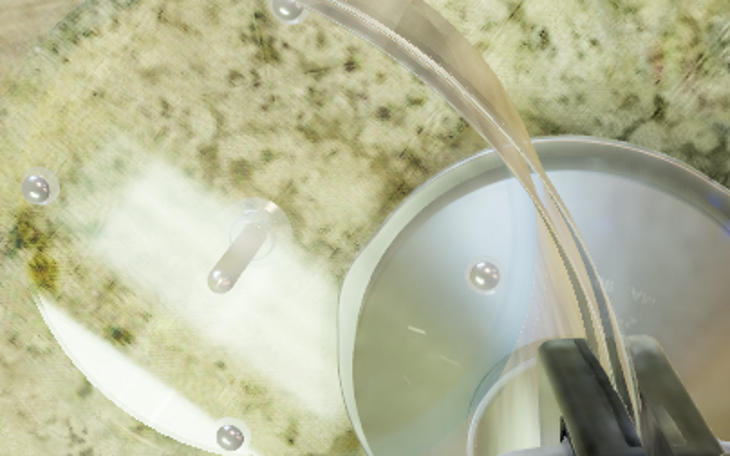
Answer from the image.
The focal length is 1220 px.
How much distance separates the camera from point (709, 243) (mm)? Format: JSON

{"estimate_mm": 332}

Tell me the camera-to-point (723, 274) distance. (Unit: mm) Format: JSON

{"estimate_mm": 331}

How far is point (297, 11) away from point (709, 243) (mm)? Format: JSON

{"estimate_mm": 150}

